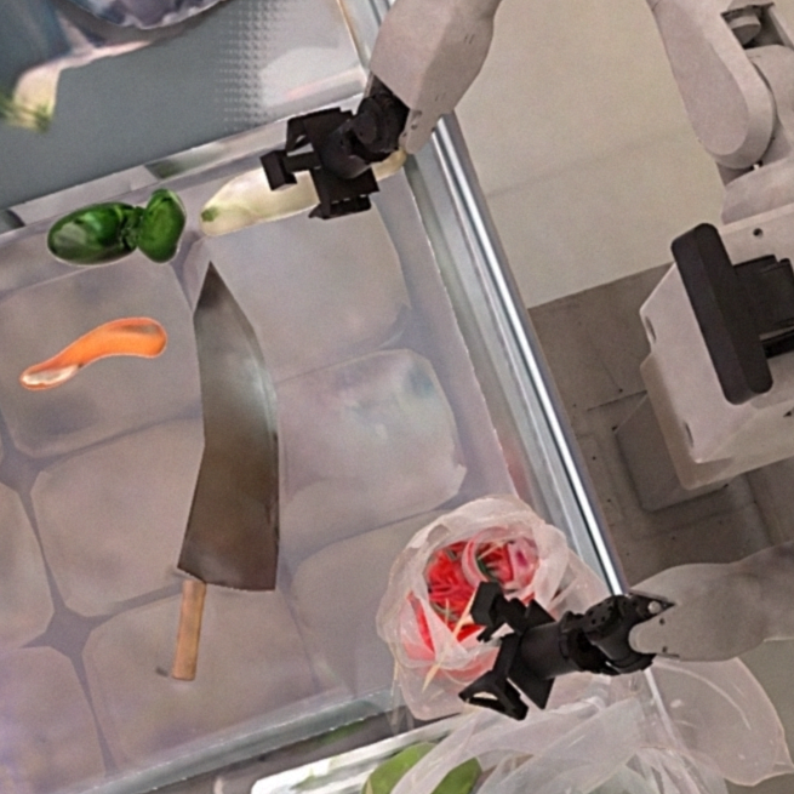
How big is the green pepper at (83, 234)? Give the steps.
True size: about 11.0 cm
Edges: (47, 234), (140, 234)
Size in pixels = 140 - 47 = 93 px
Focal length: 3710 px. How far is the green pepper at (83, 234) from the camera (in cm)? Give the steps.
Depth = focal length * true size / size in pixels = 3710 * 11.0 / 93 = 438.8 cm
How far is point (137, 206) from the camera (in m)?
4.389
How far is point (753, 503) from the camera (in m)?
4.976
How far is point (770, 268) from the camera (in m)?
3.621
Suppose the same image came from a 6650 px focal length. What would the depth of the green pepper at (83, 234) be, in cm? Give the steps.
Depth = focal length * true size / size in pixels = 6650 * 11.0 / 93 = 786.6 cm
